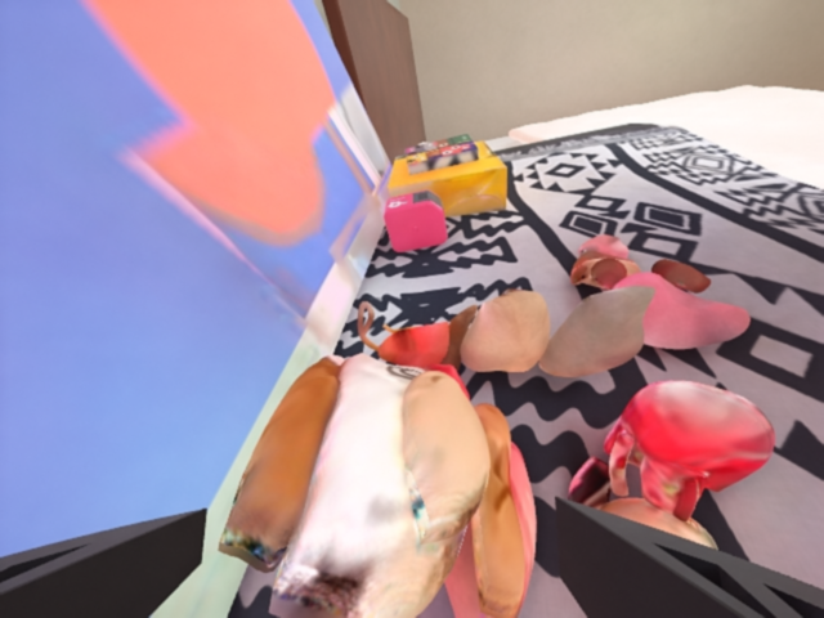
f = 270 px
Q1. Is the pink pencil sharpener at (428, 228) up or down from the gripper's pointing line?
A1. up

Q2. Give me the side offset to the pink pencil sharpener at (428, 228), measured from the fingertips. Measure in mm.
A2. right 28

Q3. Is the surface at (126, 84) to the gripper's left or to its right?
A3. left

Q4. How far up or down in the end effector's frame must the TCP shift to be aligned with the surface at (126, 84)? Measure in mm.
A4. up 190

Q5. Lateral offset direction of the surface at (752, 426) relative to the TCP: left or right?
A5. right

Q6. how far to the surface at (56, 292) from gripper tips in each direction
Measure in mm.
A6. left 142, up 62, forward 47

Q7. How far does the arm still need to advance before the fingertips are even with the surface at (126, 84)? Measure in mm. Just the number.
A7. 74

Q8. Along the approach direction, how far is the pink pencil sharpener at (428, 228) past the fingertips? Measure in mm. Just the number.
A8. 274

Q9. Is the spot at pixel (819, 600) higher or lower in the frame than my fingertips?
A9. Lower.

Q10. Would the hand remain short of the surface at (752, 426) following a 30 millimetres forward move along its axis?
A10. Yes.

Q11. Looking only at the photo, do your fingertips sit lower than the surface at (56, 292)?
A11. Yes.

